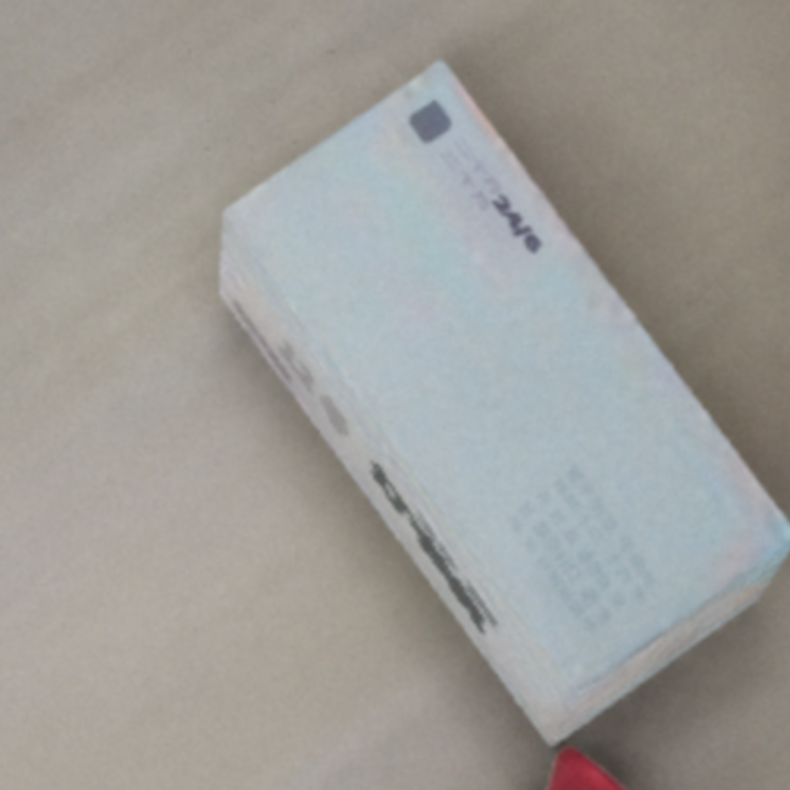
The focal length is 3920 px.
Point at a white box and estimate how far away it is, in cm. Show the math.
Pixel: (587, 587)
Edges: (313, 147), (683, 653)
Size in the image = √((683 − 313)² + (653 − 147)²) = 627 px
Real size ≈ 13.1 cm
Depth = focal length × real size ÷ size in the image = 3920 × 13.1 ÷ 627 = 81.9 cm
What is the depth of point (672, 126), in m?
0.89
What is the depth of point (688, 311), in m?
0.88
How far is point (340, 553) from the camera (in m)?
0.86
